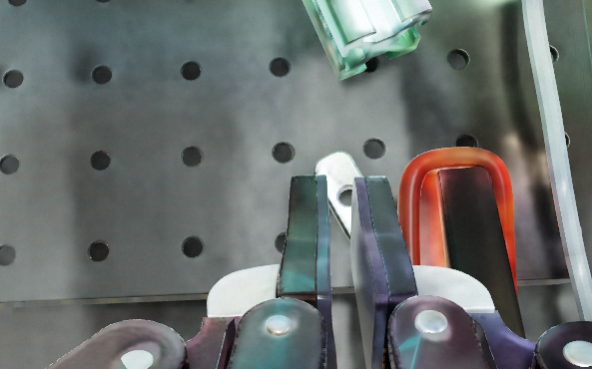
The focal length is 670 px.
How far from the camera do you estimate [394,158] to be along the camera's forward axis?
18.6 centimetres

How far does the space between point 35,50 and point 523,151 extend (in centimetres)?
14.2

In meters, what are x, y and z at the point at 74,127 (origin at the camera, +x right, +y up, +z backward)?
(-0.063, 0.016, -0.190)

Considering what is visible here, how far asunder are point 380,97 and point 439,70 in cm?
1.9

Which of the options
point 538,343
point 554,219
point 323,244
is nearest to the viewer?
point 538,343

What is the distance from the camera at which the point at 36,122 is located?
0.19 m

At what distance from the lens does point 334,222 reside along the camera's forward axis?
18.3 centimetres

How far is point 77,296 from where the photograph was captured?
18.0 centimetres

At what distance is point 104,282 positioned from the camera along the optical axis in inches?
7.11

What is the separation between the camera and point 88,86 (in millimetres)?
193

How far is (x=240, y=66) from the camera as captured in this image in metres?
0.19

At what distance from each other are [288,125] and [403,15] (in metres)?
0.04

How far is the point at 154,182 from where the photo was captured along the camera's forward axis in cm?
18.6

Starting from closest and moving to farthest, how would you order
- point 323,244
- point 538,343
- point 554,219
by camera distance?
point 538,343
point 323,244
point 554,219

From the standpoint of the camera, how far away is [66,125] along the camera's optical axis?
19.0cm

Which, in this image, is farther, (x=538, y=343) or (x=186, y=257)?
(x=186, y=257)

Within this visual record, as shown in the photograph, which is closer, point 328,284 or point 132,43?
point 328,284

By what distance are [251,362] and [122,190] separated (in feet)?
0.37

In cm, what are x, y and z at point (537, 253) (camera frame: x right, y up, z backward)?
(6.5, -1.9, -17.9)

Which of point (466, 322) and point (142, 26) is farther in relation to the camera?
point (142, 26)

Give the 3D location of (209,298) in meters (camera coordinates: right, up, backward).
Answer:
(-0.013, -0.018, -0.103)

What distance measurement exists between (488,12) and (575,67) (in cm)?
2.9

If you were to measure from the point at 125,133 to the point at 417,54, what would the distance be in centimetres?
8.6
